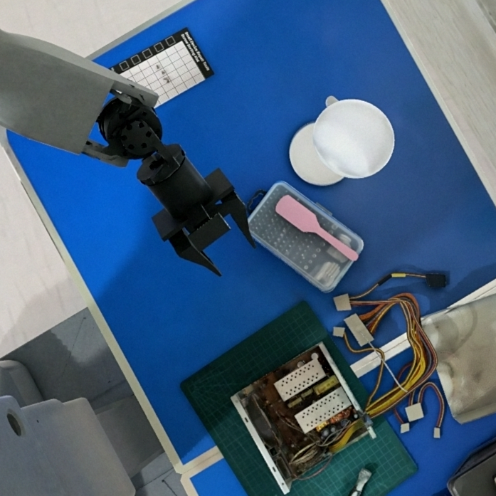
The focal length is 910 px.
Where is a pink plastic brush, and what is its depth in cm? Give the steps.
Location: (295, 216)
Opposite edges: (279, 201), (357, 258)
Apparent span = sqrt((357 - 279)^2 + (258 - 201)^2) = 97 px
Physical span: about 13.7 cm
Distance = focal length * physical span / apparent span = 910 * 13.7 / 97 = 128.5 cm
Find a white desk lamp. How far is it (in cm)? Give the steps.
Location: (359, 127)
Opposite edges: (314, 121), (373, 173)
Apparent span = sqrt((373 - 314)^2 + (173 - 121)^2) = 79 px
Physical span: about 9.8 cm
Distance = focal length * physical span / apparent span = 910 * 9.8 / 79 = 112.9 cm
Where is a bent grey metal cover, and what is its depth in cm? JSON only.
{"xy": [485, 365], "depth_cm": 131.9}
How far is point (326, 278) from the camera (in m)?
1.291
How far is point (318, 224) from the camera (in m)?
1.287
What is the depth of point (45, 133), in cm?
96.3
